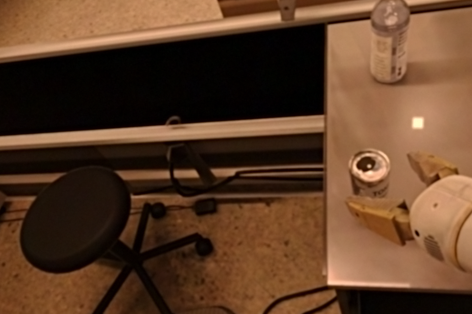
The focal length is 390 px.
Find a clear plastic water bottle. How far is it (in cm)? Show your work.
Pixel: (390, 40)
Edges: (371, 39), (407, 39)
Size in the image = 407 - 371 = 36 px
Physical size ≈ 6.2 cm
Depth = focal length × physical size / size in the image = 390 × 6.2 / 36 = 67.2 cm
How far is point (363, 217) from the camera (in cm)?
46.5
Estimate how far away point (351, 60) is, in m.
0.83
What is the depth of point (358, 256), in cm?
57.7
